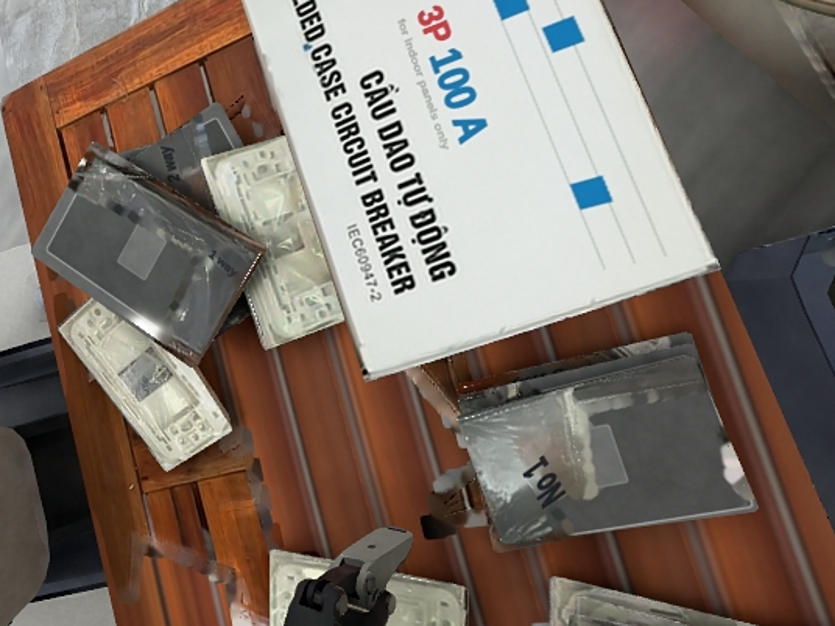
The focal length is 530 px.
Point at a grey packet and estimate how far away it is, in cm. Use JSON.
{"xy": [594, 439], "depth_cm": 26.7}
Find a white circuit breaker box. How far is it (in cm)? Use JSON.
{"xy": [449, 3], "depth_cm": 24.6}
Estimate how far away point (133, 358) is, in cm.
36.0
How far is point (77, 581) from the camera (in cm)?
64.4
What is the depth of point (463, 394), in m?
0.301
